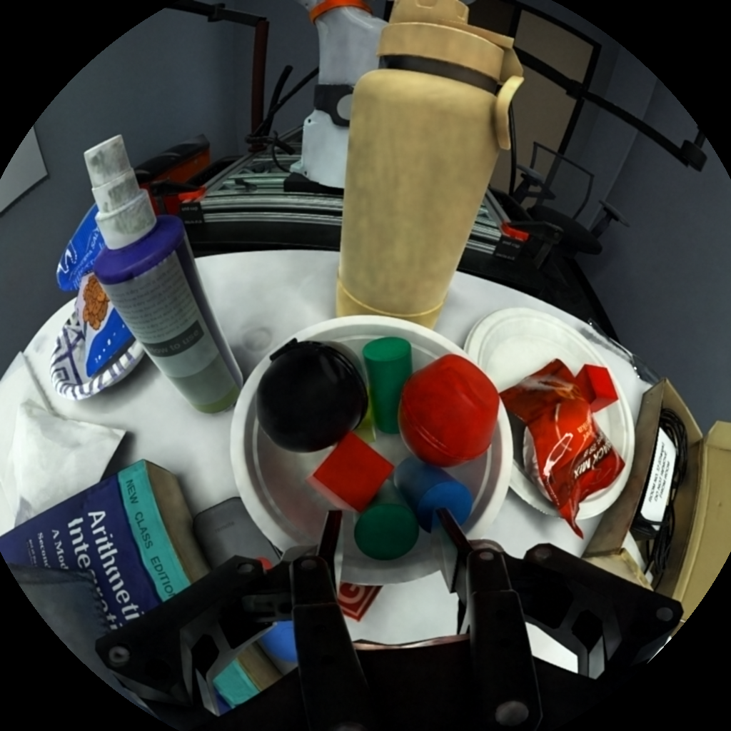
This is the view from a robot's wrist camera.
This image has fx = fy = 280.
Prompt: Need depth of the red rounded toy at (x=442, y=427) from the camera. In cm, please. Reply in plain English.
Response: It's roughly 13.0 cm from the lens.

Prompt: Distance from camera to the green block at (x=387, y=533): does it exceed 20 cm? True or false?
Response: False.

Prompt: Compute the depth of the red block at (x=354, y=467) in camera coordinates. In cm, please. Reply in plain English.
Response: About 12.5 cm from the camera.

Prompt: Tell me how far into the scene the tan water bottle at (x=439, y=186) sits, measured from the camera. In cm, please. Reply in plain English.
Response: I'd estimate 12.0 cm.

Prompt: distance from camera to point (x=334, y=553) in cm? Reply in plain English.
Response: The depth is 7.9 cm.

